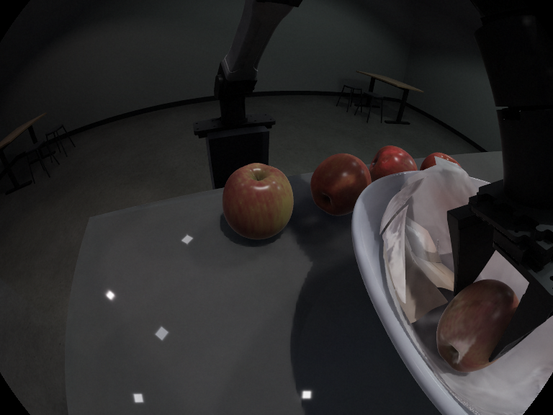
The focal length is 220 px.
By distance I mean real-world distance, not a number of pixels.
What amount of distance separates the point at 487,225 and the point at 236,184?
9.10 inches

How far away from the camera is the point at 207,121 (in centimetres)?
50.6

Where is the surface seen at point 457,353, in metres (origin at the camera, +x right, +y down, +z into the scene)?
(0.140, 0.113, 0.104)

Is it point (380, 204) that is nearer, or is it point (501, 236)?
point (501, 236)

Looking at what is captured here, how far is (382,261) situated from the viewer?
150mm

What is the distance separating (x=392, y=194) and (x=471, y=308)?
13.0 cm

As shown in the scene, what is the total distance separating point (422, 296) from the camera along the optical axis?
5.50 inches

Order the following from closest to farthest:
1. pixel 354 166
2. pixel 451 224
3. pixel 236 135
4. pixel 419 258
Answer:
pixel 451 224, pixel 419 258, pixel 354 166, pixel 236 135

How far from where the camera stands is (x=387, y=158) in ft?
0.938

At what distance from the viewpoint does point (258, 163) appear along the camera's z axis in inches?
9.16

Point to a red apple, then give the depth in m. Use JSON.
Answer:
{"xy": [344, 182], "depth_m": 0.238}

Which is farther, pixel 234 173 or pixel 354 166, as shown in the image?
pixel 354 166

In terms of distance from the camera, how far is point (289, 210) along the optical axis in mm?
230

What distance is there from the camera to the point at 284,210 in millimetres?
219

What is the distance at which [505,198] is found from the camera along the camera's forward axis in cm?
8.6

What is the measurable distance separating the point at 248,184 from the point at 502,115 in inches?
8.23

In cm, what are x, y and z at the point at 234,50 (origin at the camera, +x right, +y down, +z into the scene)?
(-7.7, -28.6, 32.9)

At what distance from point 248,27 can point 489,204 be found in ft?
1.213
